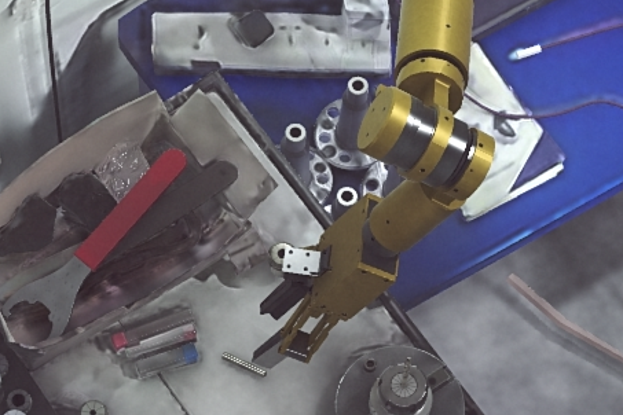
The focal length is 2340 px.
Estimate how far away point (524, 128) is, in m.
2.886
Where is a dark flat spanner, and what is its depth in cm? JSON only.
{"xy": [146, 226], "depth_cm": 244.8}
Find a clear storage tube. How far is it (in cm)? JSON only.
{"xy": [191, 353], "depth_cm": 242.4}
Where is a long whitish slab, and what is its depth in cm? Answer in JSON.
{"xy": [333, 44], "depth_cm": 291.8}
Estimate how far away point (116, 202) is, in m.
2.458
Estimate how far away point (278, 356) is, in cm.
229.3
